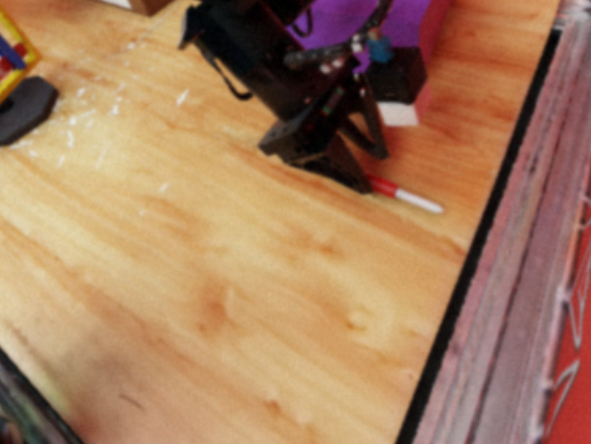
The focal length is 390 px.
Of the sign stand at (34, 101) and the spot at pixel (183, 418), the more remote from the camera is the sign stand at (34, 101).
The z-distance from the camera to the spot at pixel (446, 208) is 36 cm.
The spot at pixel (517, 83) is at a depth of 41 cm.
